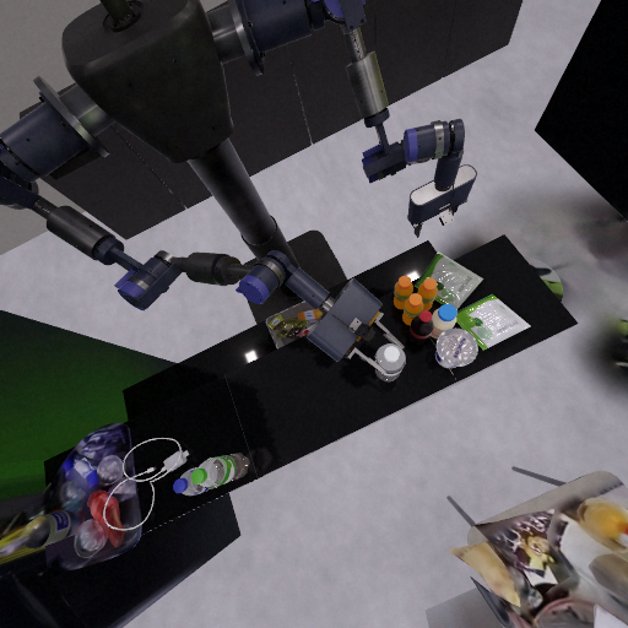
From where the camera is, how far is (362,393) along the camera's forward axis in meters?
0.910

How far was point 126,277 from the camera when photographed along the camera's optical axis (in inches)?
30.97

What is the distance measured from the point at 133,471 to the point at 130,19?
3.637ft

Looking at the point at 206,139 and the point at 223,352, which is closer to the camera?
the point at 206,139

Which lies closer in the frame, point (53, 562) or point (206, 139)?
point (206, 139)

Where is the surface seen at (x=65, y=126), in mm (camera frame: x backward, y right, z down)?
(-697, -533, -401)

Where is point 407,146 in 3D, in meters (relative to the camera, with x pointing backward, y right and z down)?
(-0.619, 0.179, -0.319)

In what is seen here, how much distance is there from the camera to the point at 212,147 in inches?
34.19

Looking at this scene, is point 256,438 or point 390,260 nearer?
point 256,438

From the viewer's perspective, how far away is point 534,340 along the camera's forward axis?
86.6 centimetres

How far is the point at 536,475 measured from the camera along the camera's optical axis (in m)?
1.462

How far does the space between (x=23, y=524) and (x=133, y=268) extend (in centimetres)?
78.5

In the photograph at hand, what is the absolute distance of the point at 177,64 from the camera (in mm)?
661

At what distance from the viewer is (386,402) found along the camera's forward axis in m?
0.889

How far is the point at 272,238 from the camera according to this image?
132.1 centimetres

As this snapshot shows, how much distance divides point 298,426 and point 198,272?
1.639ft

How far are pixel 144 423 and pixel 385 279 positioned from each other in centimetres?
106.9
